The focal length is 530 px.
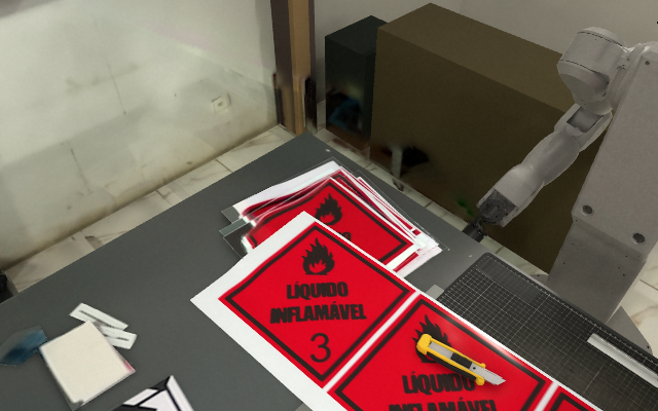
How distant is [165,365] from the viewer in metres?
1.001

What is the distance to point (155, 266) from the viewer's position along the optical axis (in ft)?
3.838

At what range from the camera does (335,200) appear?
4.260ft

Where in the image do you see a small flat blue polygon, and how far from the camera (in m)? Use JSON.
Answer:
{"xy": [14, 348], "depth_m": 1.023}

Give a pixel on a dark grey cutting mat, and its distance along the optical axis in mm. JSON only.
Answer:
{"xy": [515, 318], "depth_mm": 1069}

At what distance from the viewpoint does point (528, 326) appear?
105.5 cm

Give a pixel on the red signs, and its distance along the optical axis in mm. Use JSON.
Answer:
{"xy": [340, 209], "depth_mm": 1280}

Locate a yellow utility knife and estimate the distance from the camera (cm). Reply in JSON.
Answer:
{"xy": [482, 374], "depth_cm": 96.2}

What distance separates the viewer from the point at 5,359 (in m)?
1.008

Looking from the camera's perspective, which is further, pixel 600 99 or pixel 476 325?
pixel 600 99

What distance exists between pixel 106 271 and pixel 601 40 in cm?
117.3

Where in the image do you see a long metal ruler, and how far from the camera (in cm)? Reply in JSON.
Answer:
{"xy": [637, 367], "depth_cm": 98.6}

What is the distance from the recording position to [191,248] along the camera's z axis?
1208 millimetres

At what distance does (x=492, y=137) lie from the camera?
2.326 meters

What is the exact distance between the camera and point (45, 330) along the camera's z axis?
1.056m

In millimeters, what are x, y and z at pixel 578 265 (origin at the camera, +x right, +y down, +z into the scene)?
(655, 158, 1394)

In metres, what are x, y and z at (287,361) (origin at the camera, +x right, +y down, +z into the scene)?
(-0.079, 0.295, 1.003)

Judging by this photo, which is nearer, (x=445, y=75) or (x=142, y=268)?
(x=142, y=268)

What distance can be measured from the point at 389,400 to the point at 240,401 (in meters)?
0.266

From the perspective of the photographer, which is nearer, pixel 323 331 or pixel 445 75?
pixel 323 331

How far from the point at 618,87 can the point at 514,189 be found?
1.315 ft

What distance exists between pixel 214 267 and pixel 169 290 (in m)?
0.106
